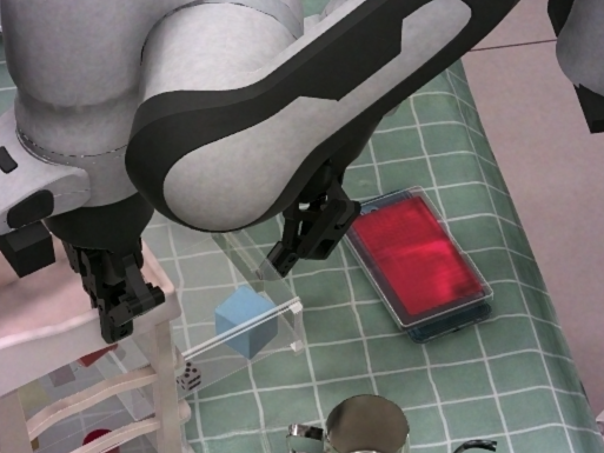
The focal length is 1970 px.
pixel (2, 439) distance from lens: 1.40 metres
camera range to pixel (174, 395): 1.48 metres
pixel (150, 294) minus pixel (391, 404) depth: -0.21 metres
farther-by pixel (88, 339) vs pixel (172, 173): 0.29 metres
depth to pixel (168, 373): 1.45 metres
